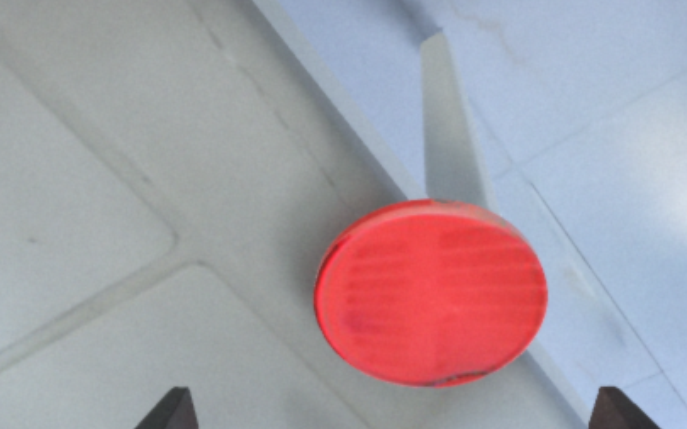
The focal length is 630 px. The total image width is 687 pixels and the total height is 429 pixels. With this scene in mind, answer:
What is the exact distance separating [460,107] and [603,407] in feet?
1.770

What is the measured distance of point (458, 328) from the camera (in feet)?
0.459

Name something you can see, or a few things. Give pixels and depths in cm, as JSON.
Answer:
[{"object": "round red disc", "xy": [424, 289], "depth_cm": 13.5}]

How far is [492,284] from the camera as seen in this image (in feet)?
0.436

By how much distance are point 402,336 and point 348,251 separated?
0.026 m

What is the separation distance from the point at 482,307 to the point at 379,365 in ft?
0.094

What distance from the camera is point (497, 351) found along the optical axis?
143mm

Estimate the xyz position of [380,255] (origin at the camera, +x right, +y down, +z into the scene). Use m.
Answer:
(0.008, 0.008, 0.131)

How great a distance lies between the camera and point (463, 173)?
1.712 ft

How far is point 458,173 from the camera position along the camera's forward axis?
0.526 metres

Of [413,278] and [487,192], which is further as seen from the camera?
[487,192]

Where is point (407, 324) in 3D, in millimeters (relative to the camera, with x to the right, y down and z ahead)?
(14, 24, 140)

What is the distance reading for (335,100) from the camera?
5.32 inches

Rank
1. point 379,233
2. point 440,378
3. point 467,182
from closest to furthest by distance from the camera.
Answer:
1. point 379,233
2. point 440,378
3. point 467,182

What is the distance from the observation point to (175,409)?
11.4 cm

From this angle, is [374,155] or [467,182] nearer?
[374,155]

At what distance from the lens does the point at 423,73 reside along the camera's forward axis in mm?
748
